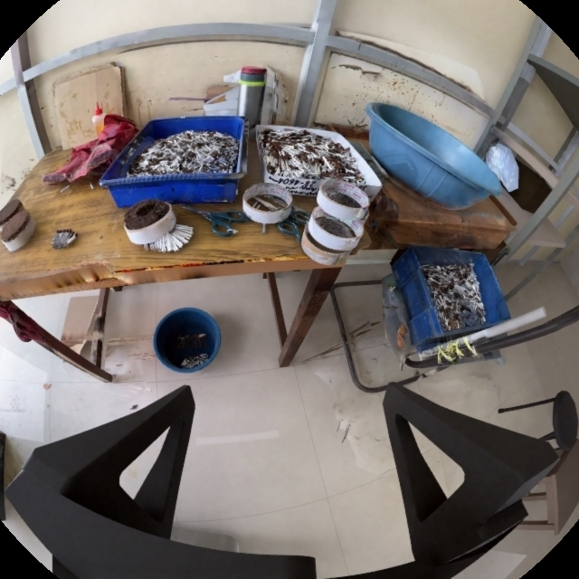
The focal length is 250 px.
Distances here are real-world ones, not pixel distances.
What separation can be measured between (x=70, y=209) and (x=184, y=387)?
21.04 inches

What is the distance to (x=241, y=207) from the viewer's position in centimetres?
43.0

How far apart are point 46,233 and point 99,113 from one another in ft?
1.305

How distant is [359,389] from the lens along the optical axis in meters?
1.066

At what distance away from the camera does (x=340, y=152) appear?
0.575 meters

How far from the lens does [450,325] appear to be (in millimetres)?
677

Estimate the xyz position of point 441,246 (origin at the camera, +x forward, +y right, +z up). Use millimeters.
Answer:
(725, 496, 141)

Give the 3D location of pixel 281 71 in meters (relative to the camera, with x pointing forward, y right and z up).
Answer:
(0.567, -0.023, 0.655)

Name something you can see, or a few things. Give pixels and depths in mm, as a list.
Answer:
- large blue basin (433,166): 489 mm
- blue rectangular tub (128,185): 349 mm
- empty white ring (269,218): 395 mm
- thin white sticks (175,234): 356 mm

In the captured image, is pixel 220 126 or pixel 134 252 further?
pixel 220 126

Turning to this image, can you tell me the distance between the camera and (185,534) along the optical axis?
53.8 centimetres

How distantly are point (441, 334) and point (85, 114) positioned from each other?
3.903 feet

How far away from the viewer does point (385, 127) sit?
50.9 cm

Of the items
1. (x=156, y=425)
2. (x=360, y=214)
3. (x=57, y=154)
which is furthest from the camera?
(x=57, y=154)

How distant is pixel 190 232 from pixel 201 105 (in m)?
0.554

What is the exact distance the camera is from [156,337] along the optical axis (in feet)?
3.177

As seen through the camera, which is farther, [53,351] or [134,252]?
[53,351]

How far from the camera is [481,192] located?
0.497 m
